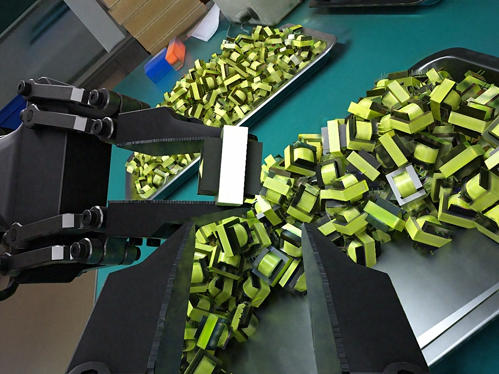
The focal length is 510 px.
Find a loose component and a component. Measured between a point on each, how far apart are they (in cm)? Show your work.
Loose component: pixel (344, 187), depth ~ 34.5 cm
Component: pixel (233, 153), depth ~ 15.9 cm
Gap in the image plane ~ 7.0 cm
Depth gap = 34.5 - 15.9 = 18.6 cm
Straight-line distance = sqrt(gap in the image plane**2 + depth gap**2) = sqrt(7.0**2 + 18.6**2) = 19.9 cm
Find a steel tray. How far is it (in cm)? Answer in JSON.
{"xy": [289, 85], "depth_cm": 69.1}
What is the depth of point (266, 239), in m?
0.382
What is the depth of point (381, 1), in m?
0.670
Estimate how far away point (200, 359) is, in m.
0.357
